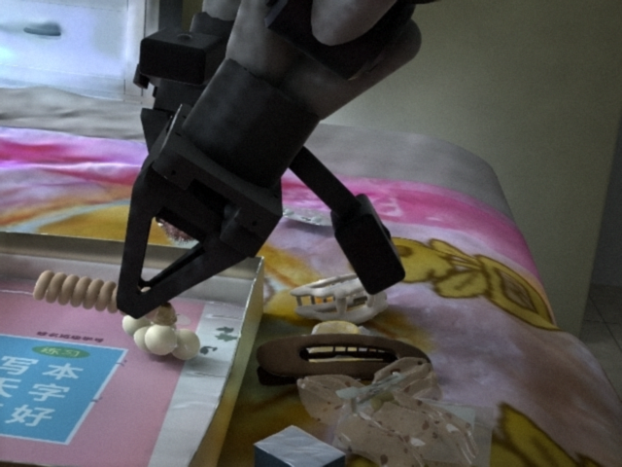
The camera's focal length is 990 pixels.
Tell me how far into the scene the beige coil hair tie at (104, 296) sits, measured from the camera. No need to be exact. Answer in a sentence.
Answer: The beige coil hair tie at (104, 296) sits about 53 cm away.
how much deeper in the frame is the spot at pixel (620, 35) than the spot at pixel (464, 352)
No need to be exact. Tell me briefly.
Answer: Close to 146 cm.
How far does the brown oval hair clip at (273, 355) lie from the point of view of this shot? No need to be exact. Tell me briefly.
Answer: Somewhere near 61 cm.
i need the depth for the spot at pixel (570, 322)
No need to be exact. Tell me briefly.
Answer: 233 cm or so.
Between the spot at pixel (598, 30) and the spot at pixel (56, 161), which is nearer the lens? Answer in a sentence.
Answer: The spot at pixel (56, 161) is in front.
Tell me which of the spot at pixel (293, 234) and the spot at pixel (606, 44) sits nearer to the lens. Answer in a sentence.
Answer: The spot at pixel (293, 234) is closer.
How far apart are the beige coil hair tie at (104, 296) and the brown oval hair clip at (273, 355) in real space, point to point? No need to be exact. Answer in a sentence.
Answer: I get 13 cm.
